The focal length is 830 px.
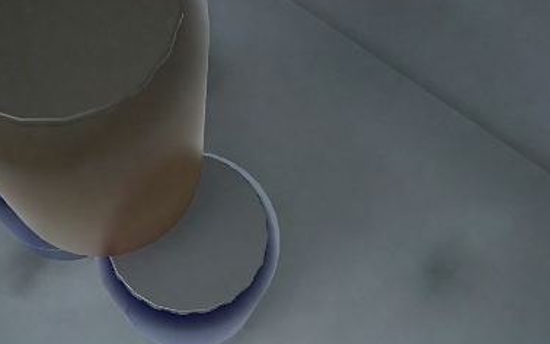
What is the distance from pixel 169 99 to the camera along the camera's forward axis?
0.170 m

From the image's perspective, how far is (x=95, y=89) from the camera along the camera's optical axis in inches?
6.22

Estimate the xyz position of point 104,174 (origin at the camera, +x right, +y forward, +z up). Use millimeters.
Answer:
(-36, 176, 0)

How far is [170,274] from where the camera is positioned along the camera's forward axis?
0.879ft

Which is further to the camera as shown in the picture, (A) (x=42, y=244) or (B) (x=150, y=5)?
(A) (x=42, y=244)

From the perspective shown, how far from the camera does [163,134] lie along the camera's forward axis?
6.93 inches

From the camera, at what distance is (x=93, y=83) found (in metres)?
0.158

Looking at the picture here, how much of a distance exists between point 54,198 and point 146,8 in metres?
0.052

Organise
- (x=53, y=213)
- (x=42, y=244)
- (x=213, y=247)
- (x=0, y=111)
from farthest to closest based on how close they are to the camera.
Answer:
(x=42, y=244) → (x=213, y=247) → (x=53, y=213) → (x=0, y=111)

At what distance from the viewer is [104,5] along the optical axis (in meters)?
0.163

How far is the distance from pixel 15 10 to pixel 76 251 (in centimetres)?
10.8

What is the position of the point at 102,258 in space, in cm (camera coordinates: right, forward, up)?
(-5.8, 27.5, -2.9)

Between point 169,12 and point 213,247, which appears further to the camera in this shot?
point 213,247

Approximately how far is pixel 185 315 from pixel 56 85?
0.421 feet

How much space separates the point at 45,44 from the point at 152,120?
0.025m

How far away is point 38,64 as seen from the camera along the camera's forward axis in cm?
15.8

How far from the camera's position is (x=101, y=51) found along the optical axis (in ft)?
0.526

